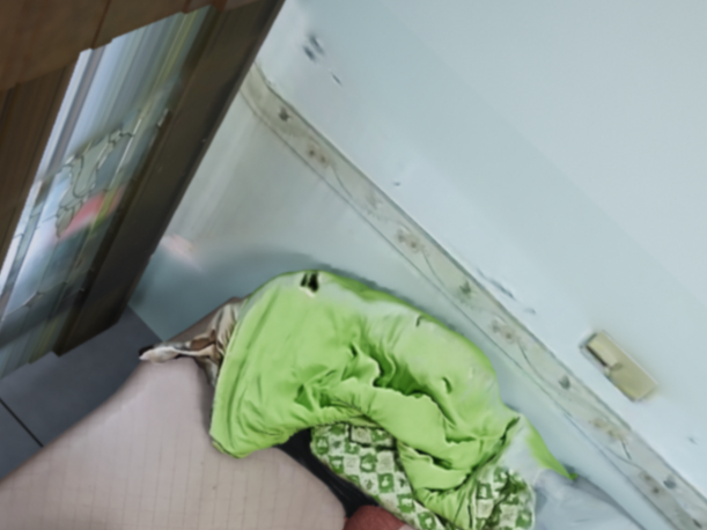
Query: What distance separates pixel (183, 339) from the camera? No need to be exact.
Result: about 2.9 m
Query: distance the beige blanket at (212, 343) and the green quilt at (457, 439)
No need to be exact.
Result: about 0.6 m
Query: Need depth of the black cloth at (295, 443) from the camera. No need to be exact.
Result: about 2.8 m
